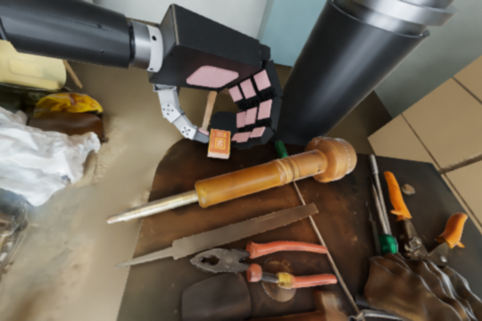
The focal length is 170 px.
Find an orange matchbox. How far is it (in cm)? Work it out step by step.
Location: (221, 148)
Opposite edges: (209, 142), (230, 145)
Size in the image = √((230 − 209)² + (145 − 142)²) = 21 px
Physical size ≈ 4.1 cm
Distance from the camera = focal length × physical size / size in the image = 170 × 4.1 / 21 = 33.2 cm
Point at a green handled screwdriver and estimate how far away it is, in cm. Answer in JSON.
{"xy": [390, 242], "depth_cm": 27.9}
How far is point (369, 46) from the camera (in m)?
0.25
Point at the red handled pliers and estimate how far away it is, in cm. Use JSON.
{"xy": [234, 266], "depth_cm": 23.3}
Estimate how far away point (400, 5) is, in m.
0.21
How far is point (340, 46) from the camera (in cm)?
27.3
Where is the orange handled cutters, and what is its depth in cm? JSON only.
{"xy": [453, 224], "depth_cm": 31.7}
